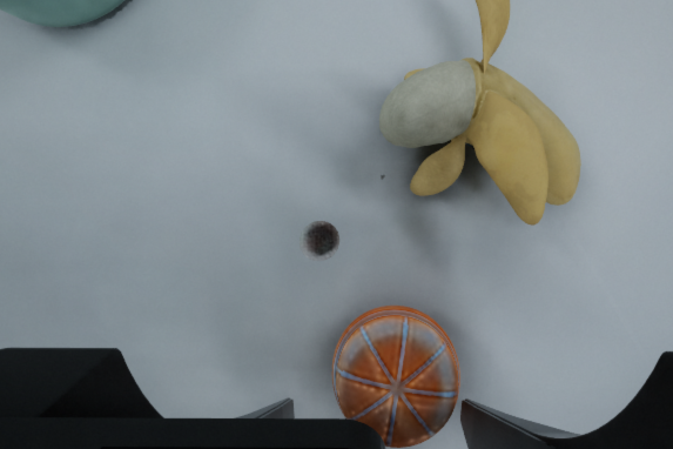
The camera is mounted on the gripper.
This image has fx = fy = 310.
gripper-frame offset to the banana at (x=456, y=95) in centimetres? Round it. right 4, up 13 and forward 3
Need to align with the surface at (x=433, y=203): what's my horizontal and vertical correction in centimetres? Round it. right 3 and up 7
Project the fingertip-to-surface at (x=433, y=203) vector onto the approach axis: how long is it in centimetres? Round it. 6
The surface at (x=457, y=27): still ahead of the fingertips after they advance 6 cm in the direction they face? yes
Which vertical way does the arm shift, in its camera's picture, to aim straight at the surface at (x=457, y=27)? up
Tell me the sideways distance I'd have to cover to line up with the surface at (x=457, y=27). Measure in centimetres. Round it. right 5
